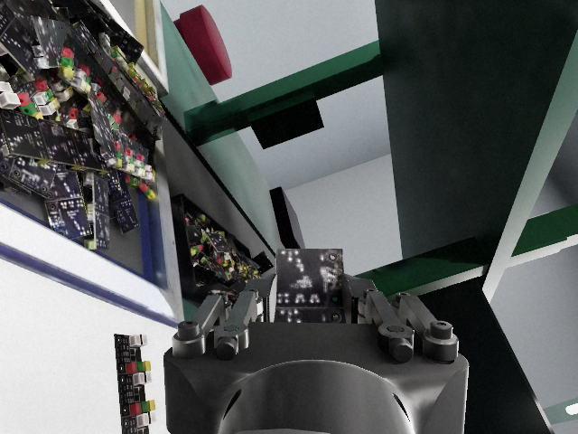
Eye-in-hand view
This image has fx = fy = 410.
- Estimate the distance between the camera and the circuit board strip @ 134,377. [centimetres] Roughly is fine. Write numbers in words.
- Thirty-seven centimetres
- I wonder if the spot at 409,220 is further away from the camera than the spot at 349,428.
- Yes
- Kindly provide the distance between the spot at 172,128 and the circuit board strip @ 134,377. [centimetres] Roughly is fine. Write numbers in words.
- Fifty centimetres
- Determine the distance from the spot at 218,371 to the spot at 331,293. [centimetres] Roughly is fine. Write numbers in words.
- Twelve centimetres
